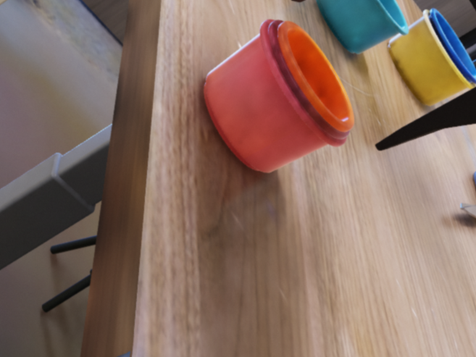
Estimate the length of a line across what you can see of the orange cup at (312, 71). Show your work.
Physical span ≈ 5.9 cm
Edge pixels: (280, 23), (351, 129)
Span in pixels = √((351 - 280)² + (129 - 23)²) = 128 px
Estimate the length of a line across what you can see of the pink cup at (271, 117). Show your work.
Physical span ≈ 5.8 cm
Edge pixels: (232, 53), (297, 159)
Span in pixels = √((297 - 232)² + (159 - 53)²) = 124 px
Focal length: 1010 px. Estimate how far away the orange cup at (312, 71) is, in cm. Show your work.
Distance from the camera = focal length × physical span / span in pixels = 1010 × 5.9 / 128 = 46.6 cm
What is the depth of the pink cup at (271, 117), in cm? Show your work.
Distance from the camera = focal length × physical span / span in pixels = 1010 × 5.8 / 124 = 47.2 cm
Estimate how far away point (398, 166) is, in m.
0.720
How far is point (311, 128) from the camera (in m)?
0.453
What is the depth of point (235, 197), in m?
0.443
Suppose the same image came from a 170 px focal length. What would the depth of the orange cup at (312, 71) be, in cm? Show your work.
Distance from the camera = focal length × physical span / span in pixels = 170 × 5.9 / 128 = 7.8 cm
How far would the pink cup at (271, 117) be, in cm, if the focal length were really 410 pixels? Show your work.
Distance from the camera = focal length × physical span / span in pixels = 410 × 5.8 / 124 = 19.2 cm
